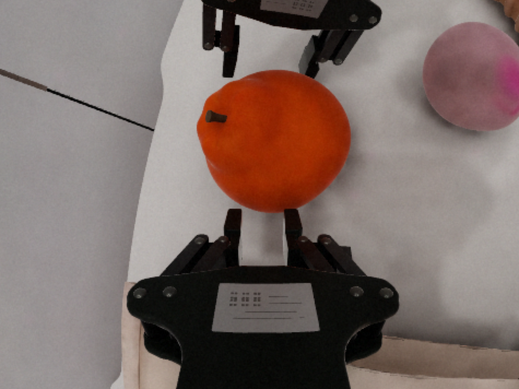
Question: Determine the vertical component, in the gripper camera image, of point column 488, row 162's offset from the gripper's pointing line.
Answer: up: 34mm

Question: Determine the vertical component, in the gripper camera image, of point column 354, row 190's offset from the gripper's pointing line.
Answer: up: 3mm

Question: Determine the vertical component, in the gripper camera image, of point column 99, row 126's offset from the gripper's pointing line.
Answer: up: 33mm

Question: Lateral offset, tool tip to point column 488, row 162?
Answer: right: 143mm

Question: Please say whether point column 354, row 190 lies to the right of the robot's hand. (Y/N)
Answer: Y

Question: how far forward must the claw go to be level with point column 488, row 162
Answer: 7mm

